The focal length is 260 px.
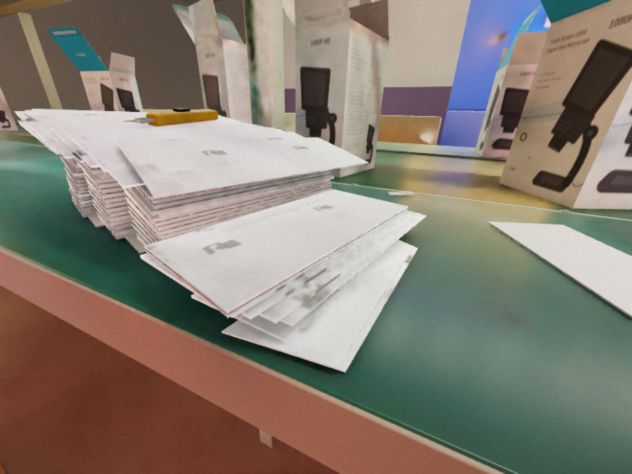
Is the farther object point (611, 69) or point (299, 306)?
point (611, 69)

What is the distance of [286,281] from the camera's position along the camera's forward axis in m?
0.121

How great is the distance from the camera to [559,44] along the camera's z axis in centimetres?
36.6

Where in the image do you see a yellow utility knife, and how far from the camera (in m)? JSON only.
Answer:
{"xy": [155, 117], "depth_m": 0.239}

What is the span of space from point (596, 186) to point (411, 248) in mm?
312

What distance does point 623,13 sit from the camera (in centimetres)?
29.2

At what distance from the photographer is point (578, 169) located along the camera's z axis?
33.8cm

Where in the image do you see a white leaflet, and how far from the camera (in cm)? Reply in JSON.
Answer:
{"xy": [217, 270], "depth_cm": 12.3}

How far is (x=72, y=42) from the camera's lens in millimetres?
897

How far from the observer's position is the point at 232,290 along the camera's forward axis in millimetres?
109

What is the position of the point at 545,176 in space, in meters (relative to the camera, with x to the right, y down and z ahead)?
(0.341, -0.090, 0.385)

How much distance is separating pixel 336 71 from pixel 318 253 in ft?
1.302

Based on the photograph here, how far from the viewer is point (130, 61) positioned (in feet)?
3.288

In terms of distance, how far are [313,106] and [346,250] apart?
0.395 meters

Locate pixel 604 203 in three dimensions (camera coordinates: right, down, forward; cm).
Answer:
(38.3, -4.4, 34.4)

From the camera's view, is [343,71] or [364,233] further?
[343,71]

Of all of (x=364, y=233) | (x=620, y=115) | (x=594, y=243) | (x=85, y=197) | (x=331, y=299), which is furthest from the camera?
(x=620, y=115)

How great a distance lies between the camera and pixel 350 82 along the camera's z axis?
1.399 ft

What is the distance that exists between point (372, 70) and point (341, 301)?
1.560ft
